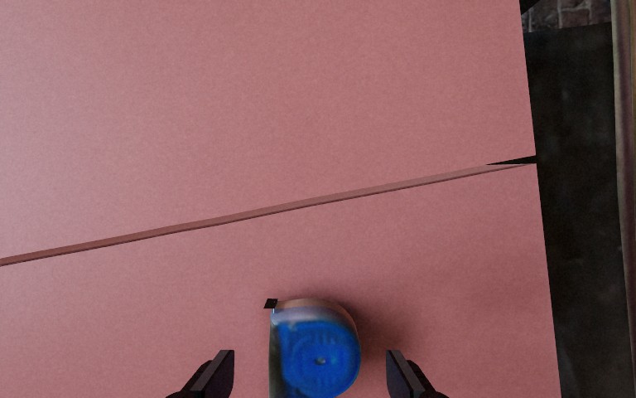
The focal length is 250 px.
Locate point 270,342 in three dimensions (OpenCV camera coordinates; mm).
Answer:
(-29, 87, 152)

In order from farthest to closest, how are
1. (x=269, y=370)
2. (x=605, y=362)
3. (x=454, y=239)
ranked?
(x=605, y=362) > (x=454, y=239) > (x=269, y=370)

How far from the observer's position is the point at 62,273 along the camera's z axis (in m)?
0.175

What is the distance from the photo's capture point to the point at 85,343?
0.180m

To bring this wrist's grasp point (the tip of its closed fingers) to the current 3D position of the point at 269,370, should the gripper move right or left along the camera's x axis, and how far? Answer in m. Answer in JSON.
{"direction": "left", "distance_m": 0.025}

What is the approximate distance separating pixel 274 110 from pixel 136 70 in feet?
0.317

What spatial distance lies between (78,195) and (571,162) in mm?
425

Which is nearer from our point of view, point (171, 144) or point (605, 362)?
point (171, 144)

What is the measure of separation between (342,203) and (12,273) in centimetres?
23.6

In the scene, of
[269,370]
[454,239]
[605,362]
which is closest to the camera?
[269,370]

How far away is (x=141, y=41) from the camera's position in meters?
0.167

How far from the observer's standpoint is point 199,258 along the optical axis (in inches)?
6.88

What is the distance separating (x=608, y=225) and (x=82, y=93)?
47.1 cm

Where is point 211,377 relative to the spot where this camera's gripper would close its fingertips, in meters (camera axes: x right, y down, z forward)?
(-0.044, -0.014, -0.033)

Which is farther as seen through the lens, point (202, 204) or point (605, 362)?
point (605, 362)

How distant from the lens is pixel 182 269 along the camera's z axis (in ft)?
0.575

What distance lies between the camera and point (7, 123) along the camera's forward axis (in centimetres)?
17.0

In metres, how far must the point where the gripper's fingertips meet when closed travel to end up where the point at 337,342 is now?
0.019

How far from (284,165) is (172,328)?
0.142 metres

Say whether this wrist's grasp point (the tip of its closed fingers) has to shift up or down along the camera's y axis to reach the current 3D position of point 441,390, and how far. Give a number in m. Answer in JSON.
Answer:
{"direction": "down", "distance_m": 0.045}

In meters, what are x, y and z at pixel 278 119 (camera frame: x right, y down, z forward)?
(-0.027, -0.054, 0.169)

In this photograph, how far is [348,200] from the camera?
171mm

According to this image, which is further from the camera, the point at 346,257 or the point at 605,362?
the point at 605,362

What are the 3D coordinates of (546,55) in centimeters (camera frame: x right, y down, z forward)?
(21.9, -13.8, 24.0)

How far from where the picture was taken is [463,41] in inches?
6.52

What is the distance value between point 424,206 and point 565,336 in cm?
25.0

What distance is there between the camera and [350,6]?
16.5cm
